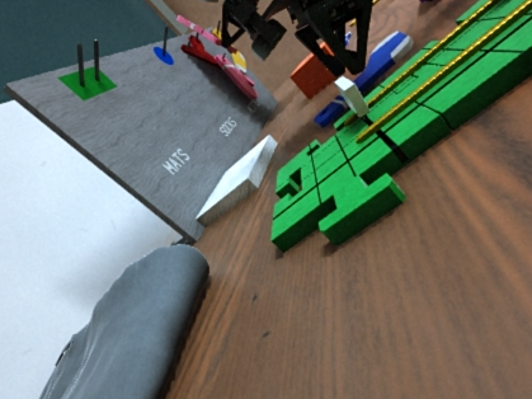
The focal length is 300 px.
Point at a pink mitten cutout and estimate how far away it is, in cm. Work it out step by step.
Pixel: (241, 83)
Opposite edges: (217, 54), (256, 98)
Size in the image = √((256 - 217)² + (98 - 54)²) = 59 px
True size ≈ 14.3 cm
Depth = focal length · true size / size in the image = 300 · 14.3 / 59 = 72.7 cm
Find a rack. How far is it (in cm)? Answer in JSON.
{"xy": [196, 130], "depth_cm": 56.1}
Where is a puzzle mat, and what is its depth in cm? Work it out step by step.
Pixel: (337, 193)
Opposite edges: (273, 243), (430, 110)
Size in the image = √((430 - 273)² + (243 - 110)²) = 206 px
True size ≈ 13.0 cm
Depth = focal length · true size / size in the image = 300 · 13.0 / 206 = 18.9 cm
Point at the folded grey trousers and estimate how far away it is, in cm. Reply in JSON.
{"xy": [151, 322], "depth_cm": 21.3}
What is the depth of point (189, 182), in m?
0.48
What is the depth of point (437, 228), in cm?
13.1
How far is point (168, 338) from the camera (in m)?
0.21
